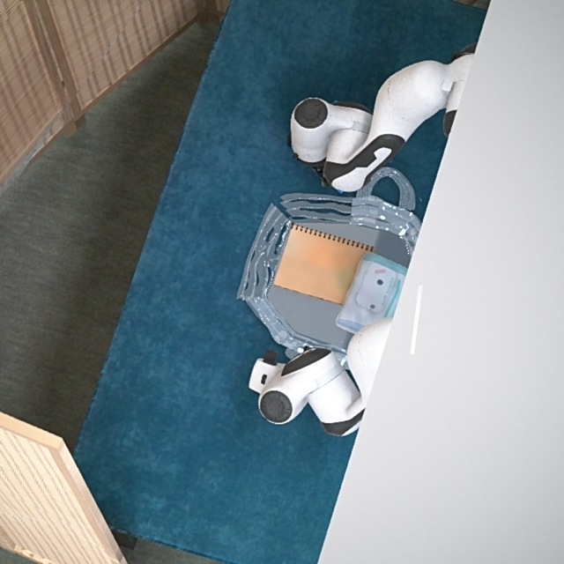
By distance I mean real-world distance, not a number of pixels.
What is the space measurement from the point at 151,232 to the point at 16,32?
60.3cm

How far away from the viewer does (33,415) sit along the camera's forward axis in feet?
17.000

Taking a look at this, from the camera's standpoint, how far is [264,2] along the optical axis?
471.2 cm

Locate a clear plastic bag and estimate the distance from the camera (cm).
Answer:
[322,330], 445.4 cm

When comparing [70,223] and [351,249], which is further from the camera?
[70,223]

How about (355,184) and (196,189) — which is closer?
(355,184)

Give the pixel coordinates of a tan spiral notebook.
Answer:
(302, 258)

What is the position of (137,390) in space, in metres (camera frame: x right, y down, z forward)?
(-0.312, 0.236, 4.425)

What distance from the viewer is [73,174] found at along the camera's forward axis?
538.8 cm

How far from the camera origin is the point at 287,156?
4589 mm

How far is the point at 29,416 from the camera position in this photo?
5181mm

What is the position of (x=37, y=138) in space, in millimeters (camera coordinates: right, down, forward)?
(-631, -369, 5265)

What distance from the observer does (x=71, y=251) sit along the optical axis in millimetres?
5319

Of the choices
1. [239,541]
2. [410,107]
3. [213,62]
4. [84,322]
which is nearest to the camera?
[410,107]

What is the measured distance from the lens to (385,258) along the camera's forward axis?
4449 millimetres

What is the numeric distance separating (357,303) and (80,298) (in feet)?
3.650

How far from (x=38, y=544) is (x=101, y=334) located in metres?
0.682

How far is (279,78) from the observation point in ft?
15.256

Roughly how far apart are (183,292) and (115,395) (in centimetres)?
27.6
